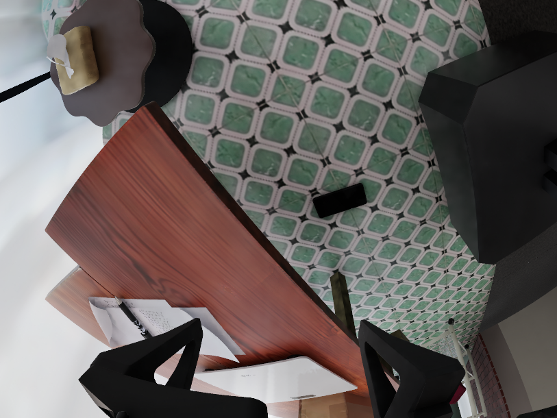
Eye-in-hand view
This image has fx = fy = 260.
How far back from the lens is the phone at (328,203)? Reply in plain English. Close to 78.3 centimeters.
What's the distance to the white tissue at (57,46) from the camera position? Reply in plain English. Close to 28.3 centimeters.
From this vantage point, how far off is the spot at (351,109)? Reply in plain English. Somewhere near 62.1 centimeters.
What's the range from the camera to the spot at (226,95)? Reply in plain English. About 61.2 centimeters.
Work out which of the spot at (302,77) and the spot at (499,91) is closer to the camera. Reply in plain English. That's the spot at (499,91).
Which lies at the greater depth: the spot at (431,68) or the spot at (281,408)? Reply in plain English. That's the spot at (281,408).
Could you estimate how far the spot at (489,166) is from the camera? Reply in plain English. Roughly 43.2 centimeters.
